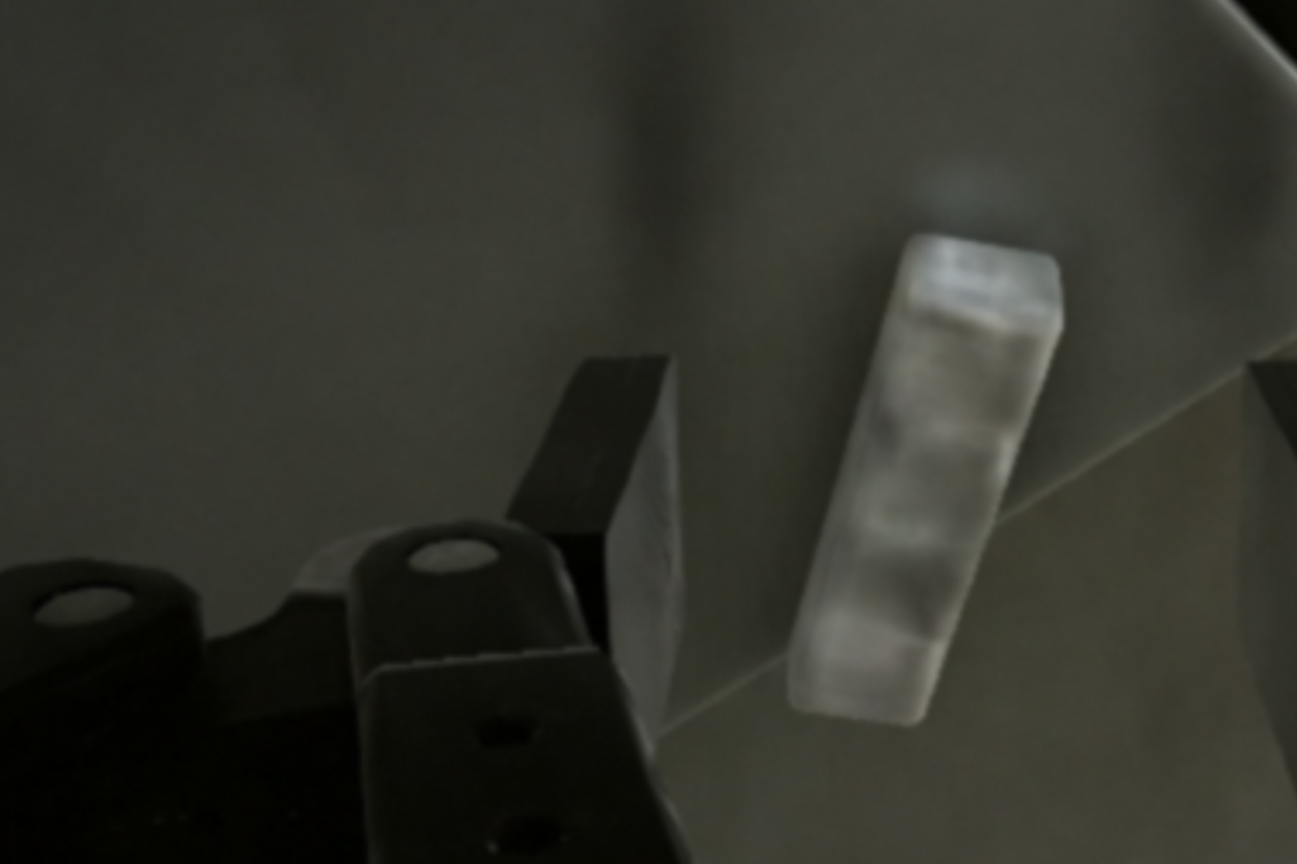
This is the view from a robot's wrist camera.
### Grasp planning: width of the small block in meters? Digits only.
0.013

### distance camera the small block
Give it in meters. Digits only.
0.177

